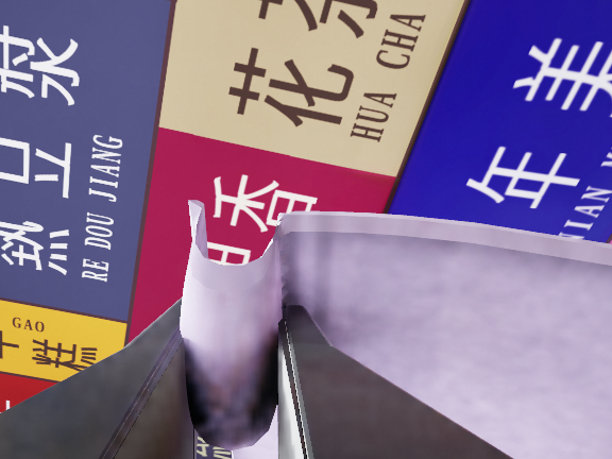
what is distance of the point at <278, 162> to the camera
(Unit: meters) About 0.576 meters.
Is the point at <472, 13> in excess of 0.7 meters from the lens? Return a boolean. False
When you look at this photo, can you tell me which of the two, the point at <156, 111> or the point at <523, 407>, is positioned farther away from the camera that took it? The point at <156, 111>.
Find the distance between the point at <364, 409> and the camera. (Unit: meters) About 0.085 meters.
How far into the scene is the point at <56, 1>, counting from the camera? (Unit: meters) About 0.501 meters.
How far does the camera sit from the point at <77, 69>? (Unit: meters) About 0.533 meters.
